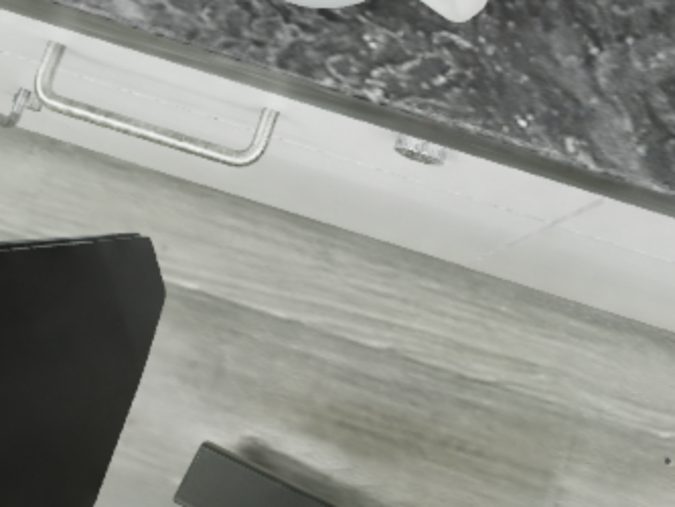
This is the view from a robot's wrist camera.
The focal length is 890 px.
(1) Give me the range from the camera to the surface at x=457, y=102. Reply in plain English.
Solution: I'd say 26.5 centimetres.
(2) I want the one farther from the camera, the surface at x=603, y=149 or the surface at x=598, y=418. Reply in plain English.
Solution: the surface at x=598, y=418
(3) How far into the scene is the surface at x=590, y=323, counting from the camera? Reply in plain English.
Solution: I'd say 110.9 centimetres.
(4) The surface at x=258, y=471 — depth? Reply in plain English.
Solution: 103.3 centimetres.
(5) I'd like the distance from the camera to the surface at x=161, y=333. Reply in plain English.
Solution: 113.9 centimetres.
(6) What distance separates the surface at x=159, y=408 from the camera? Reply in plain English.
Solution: About 113.4 centimetres from the camera.
